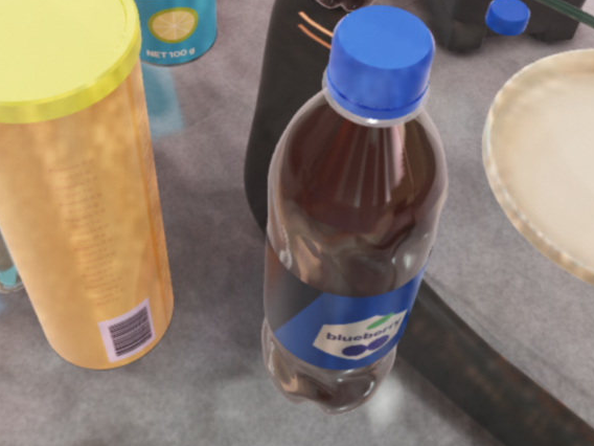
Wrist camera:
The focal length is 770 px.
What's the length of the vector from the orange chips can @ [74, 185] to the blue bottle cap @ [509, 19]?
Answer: approximately 15.0in
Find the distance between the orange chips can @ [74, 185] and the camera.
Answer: approximately 10.7in
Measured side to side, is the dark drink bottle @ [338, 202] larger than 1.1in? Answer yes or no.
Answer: yes
